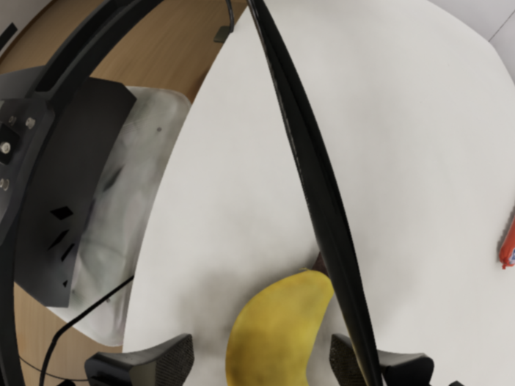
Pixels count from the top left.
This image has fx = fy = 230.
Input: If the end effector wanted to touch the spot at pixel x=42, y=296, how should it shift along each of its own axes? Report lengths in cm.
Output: left by 32.3 centimetres; down by 4.2 centimetres; forward by 8.7 centimetres
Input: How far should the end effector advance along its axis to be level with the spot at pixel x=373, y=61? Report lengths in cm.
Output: 5.6 centimetres
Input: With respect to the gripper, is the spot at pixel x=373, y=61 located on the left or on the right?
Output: right
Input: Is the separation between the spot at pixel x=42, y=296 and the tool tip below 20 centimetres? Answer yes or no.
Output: no
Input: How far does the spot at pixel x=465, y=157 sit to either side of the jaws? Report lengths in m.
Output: right by 0.222 metres
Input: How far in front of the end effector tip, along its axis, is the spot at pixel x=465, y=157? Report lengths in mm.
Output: 45 millimetres
